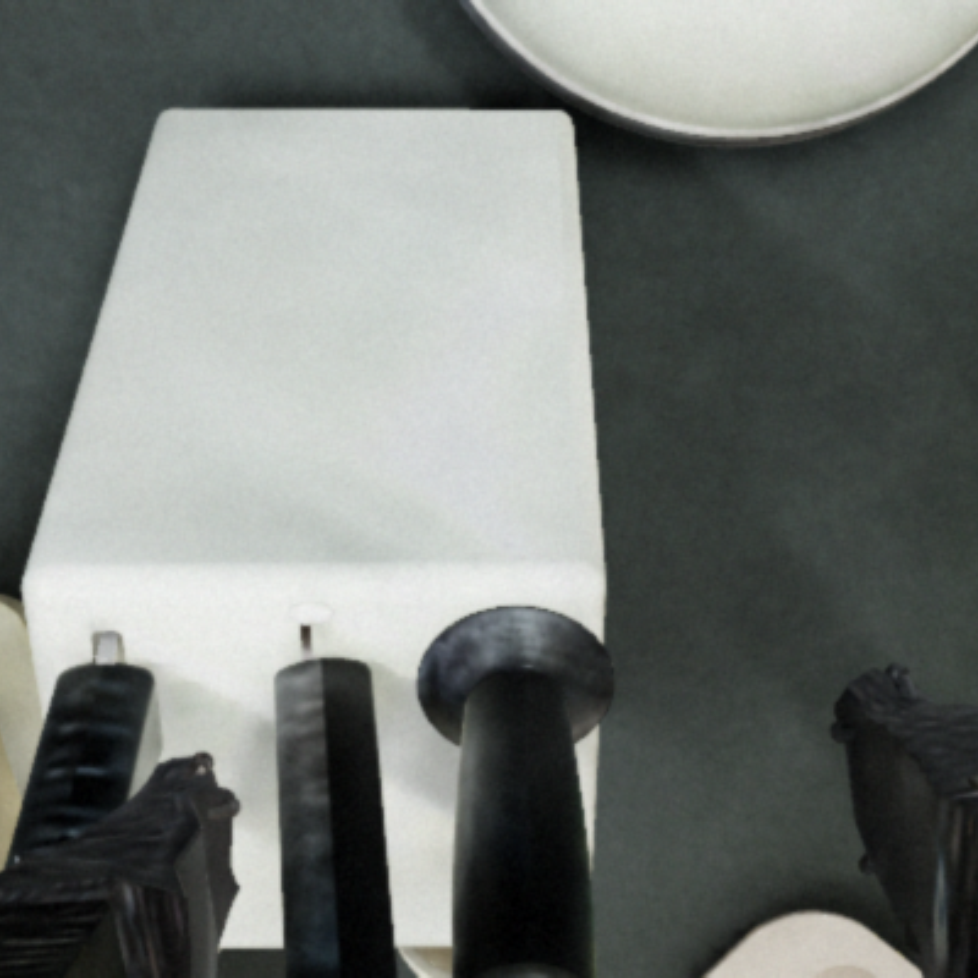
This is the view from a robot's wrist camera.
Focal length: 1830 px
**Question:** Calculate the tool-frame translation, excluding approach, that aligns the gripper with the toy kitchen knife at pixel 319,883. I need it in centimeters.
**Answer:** 2.0 centimeters left, then 3.9 centimeters down

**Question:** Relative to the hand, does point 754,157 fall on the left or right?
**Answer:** right

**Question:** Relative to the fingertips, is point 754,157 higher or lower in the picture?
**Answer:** higher

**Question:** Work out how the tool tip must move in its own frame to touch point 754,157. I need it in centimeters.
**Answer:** 6.0 centimeters right, then 2.0 centimeters down, then 21.6 centimeters forward

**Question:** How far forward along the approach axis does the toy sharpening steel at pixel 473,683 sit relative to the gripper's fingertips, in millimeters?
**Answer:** approx. 63 millimeters

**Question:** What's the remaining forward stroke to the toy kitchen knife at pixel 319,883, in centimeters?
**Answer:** approx. 3.3 centimeters

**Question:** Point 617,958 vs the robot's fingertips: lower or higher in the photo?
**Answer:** lower

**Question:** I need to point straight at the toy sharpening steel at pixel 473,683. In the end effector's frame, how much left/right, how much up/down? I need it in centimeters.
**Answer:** 0.2 centimeters left, then 3.4 centimeters down

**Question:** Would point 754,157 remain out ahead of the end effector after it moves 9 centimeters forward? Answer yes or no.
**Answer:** yes

